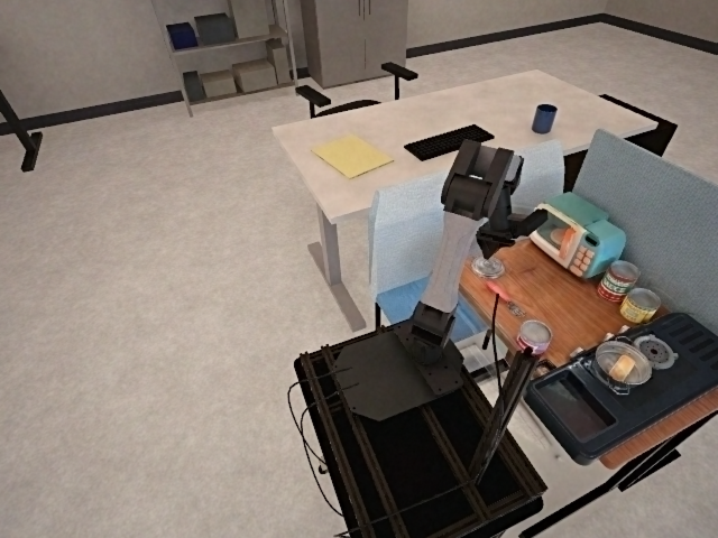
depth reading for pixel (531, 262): 44.8 inches
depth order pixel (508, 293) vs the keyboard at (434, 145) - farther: The keyboard at (434, 145)
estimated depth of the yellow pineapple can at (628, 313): 38.4 inches
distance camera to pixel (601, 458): 30.2 inches
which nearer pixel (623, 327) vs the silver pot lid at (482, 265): Pixel (623, 327)
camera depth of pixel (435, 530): 29.0 inches
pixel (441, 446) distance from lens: 31.7 inches
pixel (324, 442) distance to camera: 33.7 inches
